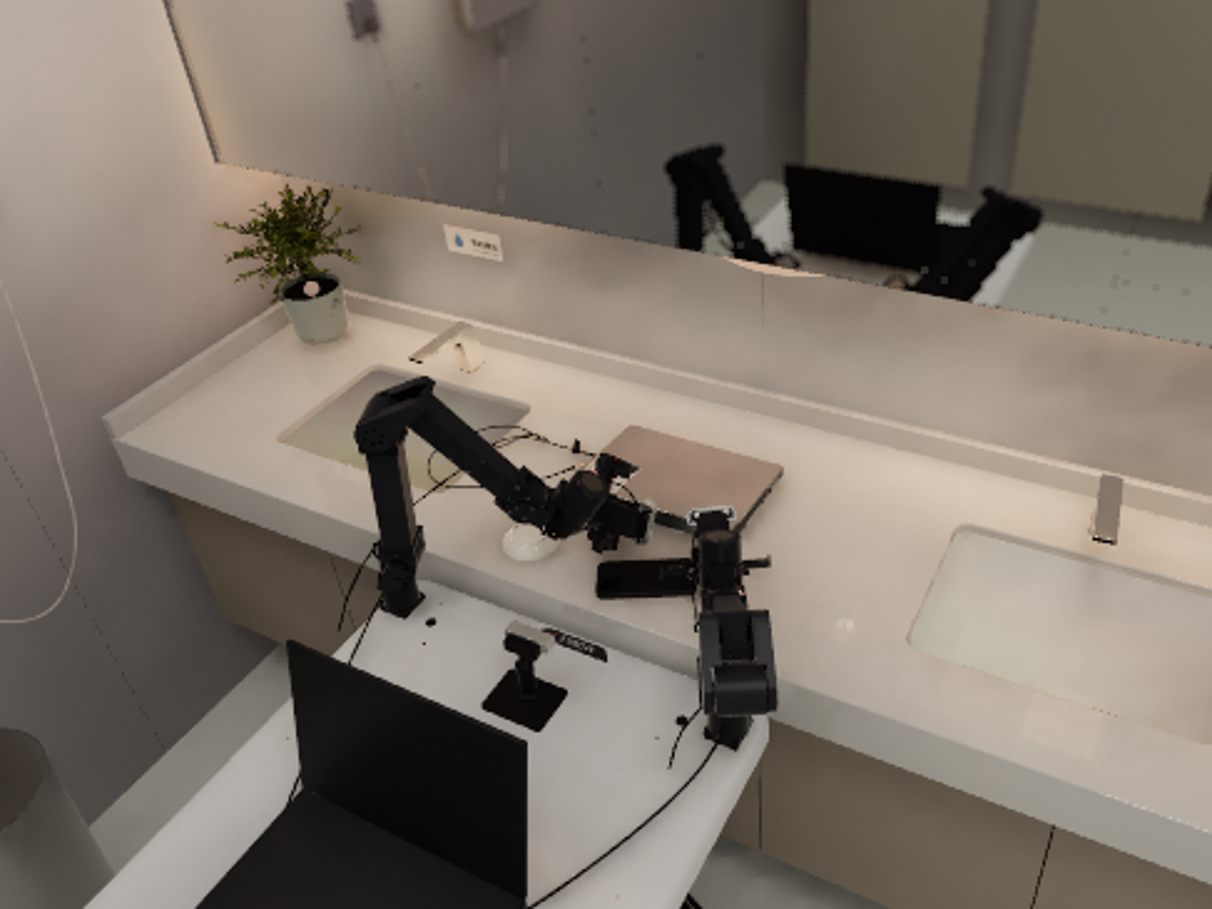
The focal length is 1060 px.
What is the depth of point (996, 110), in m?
1.410
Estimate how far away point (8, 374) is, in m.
1.948
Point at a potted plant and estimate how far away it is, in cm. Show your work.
Position in the image: (314, 320)
Edge pixels: (270, 206), (338, 338)
Size in the image = √((338 - 270)² + (338 - 206)²) = 148 px
True size ≈ 32.3 cm
Distance = focal length × true size / size in the image = 1060 × 32.3 / 148 = 231.3 cm
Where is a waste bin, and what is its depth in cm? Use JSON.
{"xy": [21, 847], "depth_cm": 183.8}
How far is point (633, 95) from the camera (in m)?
1.664
